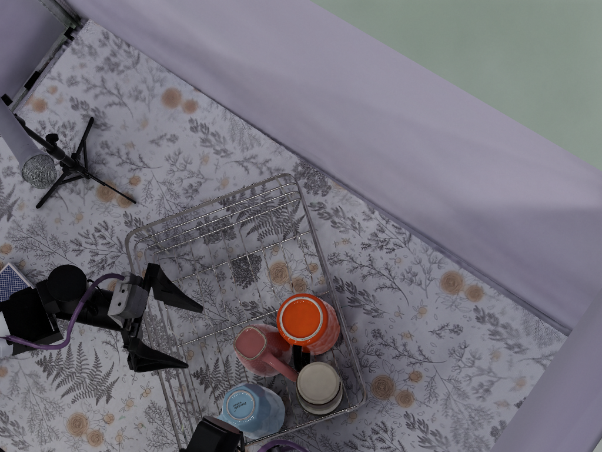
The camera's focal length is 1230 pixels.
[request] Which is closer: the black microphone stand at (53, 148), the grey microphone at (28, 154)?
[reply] The grey microphone
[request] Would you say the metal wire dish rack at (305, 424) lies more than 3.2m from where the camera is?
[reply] No
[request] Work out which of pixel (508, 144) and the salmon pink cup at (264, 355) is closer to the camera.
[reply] Pixel (508, 144)
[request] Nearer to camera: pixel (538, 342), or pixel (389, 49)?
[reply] Pixel (389, 49)
